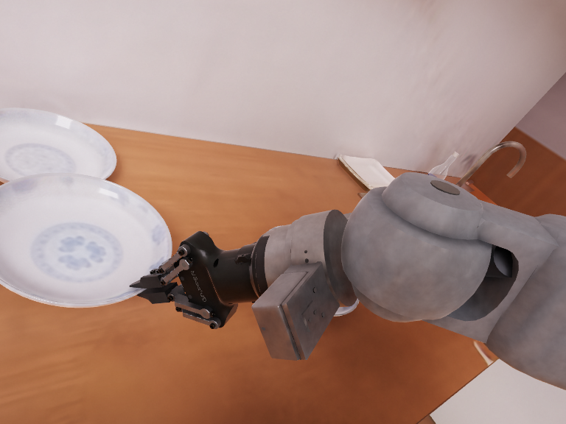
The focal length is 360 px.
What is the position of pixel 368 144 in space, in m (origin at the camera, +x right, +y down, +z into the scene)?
(0.294, -0.234, 1.269)

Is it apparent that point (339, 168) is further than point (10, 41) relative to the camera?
Yes

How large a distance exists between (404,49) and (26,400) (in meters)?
1.105

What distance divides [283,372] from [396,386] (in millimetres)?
209

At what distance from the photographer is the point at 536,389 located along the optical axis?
138.4 centimetres

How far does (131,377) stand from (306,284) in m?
0.284

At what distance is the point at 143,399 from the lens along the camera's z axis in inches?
15.18

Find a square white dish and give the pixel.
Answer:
(363, 168)

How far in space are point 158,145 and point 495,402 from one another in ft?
5.279

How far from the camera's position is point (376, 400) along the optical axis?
54.4cm

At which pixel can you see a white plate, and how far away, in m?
(121, 232), 0.465 m

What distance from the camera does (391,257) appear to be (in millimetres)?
218

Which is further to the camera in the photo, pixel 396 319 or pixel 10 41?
pixel 10 41

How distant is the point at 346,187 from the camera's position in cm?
109.5

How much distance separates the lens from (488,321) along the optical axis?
245 mm

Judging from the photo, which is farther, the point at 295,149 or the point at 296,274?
the point at 295,149

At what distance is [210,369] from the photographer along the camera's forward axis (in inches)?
17.70

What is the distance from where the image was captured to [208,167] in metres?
0.799

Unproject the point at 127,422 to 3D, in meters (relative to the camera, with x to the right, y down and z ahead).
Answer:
(-0.158, 0.214, 0.363)
